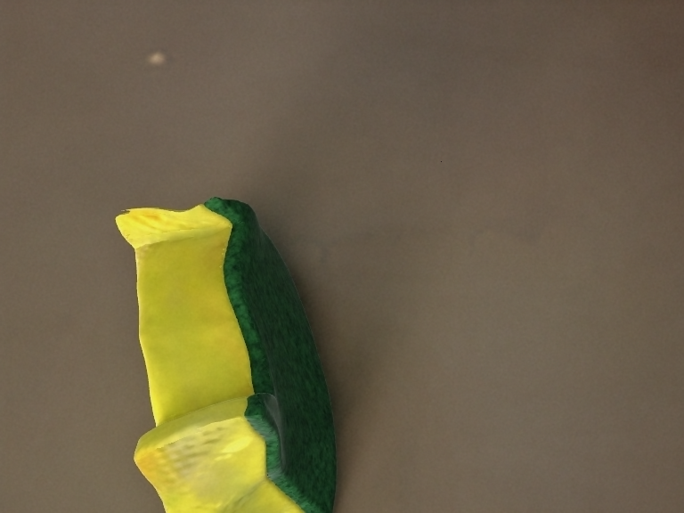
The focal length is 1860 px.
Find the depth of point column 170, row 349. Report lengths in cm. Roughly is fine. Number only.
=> 39
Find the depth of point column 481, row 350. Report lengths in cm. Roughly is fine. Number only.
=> 41
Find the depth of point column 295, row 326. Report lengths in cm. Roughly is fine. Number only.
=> 42
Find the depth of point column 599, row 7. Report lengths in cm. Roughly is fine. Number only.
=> 44
